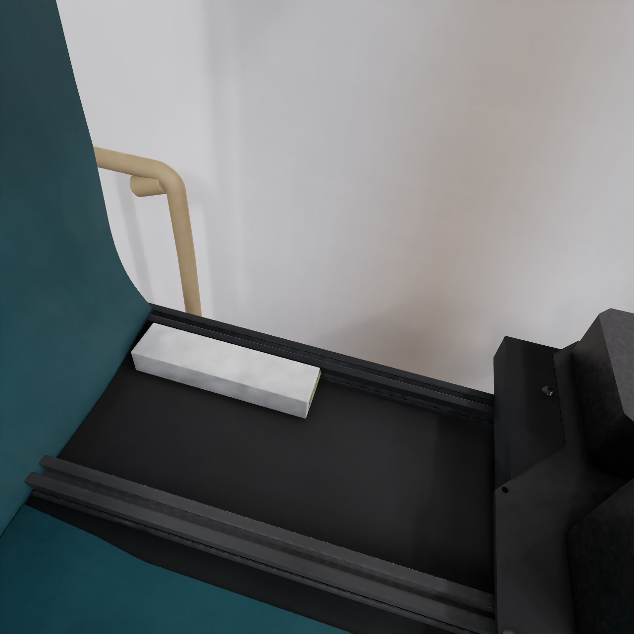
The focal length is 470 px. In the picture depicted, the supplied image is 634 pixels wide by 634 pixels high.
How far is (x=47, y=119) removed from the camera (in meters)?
0.271

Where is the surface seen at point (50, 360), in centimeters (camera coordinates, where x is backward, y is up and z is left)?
(-31.3, -2.9, 17.7)

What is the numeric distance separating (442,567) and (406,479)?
0.196ft

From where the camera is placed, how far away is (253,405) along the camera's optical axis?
369 millimetres

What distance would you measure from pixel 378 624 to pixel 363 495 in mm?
77

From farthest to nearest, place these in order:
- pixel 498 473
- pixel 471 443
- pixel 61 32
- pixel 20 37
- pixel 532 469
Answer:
pixel 471 443 → pixel 498 473 → pixel 532 469 → pixel 61 32 → pixel 20 37

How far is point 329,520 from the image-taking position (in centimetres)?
31.0

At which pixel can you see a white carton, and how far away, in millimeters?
(233, 380), 356 millimeters

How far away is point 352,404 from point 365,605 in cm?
14.2

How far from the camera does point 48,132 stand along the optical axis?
0.901 ft

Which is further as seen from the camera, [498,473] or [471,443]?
[471,443]

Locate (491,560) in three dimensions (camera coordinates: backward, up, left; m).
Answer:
(-0.301, -0.156, -0.112)

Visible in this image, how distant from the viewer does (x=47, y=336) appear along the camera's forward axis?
311 mm

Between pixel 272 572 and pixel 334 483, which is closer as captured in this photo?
pixel 272 572

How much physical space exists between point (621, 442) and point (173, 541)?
0.282 metres

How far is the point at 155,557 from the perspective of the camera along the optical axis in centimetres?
28.4

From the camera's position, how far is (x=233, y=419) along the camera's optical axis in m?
0.359

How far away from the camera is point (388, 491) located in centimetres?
32.9
